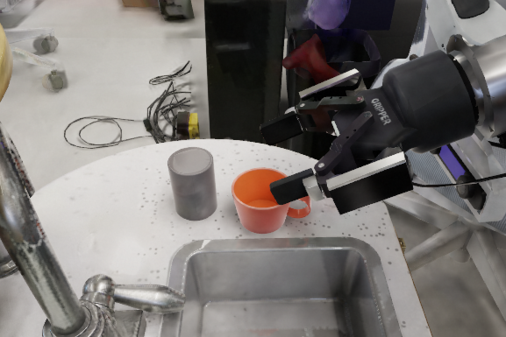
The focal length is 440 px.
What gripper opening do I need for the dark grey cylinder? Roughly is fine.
4 centimetres

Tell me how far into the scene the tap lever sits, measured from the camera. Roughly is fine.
32 centimetres

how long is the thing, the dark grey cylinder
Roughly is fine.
7 centimetres

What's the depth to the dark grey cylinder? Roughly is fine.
42 centimetres

